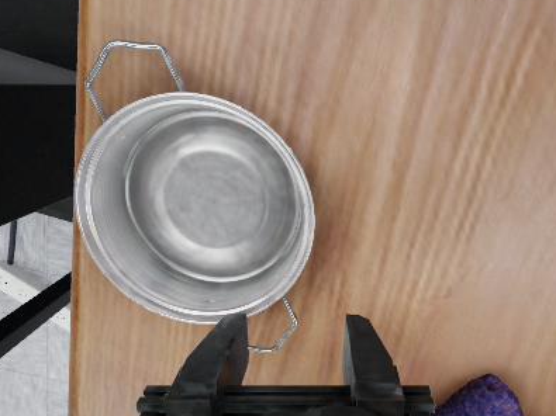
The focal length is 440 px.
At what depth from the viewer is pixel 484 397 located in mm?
214

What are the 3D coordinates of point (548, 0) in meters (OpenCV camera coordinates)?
(0.111, -0.084, 0.177)

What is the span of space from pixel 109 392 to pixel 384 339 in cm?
16.2

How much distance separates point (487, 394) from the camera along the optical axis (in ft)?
0.70

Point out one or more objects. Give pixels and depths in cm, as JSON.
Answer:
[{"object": "silver pot", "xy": [144, 179], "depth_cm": 21.9}]

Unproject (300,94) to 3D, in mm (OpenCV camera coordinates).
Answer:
(11, -49, 201)

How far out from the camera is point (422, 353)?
0.23 m

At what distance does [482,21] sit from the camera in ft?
0.60

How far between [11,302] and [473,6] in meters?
1.21

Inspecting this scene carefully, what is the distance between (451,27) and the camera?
0.18m

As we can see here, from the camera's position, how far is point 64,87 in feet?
2.06

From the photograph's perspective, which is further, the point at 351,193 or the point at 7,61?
the point at 7,61

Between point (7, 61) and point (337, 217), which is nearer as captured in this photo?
point (337, 217)

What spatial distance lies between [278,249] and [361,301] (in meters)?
0.05

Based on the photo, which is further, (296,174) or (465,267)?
(465,267)

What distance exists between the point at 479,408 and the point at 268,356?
117mm

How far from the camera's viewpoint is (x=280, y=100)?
0.665 ft

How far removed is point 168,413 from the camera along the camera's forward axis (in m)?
0.14
